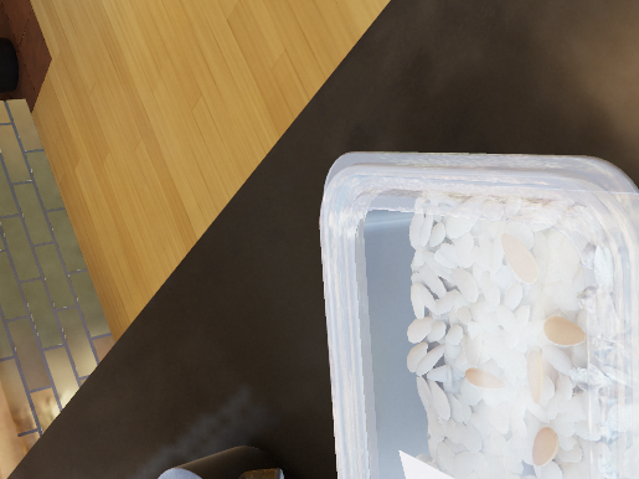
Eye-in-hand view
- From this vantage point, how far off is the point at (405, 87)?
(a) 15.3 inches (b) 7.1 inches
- a
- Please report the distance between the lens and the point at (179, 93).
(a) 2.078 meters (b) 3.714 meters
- a
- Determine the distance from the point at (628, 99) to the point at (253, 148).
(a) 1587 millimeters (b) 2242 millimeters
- a
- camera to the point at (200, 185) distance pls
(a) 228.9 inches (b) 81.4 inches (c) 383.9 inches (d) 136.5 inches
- b
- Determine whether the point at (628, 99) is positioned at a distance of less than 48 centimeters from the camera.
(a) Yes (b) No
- a
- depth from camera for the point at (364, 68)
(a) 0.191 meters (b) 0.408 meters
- b
